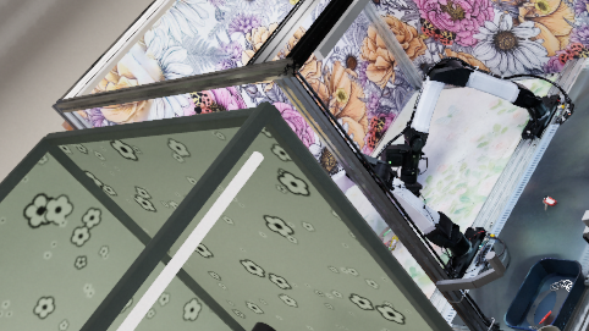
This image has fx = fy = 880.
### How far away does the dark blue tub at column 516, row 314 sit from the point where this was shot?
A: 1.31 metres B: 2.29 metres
B

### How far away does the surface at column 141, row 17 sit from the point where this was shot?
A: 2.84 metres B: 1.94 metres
A

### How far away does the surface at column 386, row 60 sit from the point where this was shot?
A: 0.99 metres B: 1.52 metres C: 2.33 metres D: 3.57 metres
D

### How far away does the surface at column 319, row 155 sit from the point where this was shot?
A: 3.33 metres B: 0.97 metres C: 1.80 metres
A

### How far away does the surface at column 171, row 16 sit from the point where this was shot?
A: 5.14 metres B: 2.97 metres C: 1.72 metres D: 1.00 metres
B

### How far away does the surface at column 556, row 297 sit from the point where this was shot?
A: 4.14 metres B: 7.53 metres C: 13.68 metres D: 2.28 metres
D

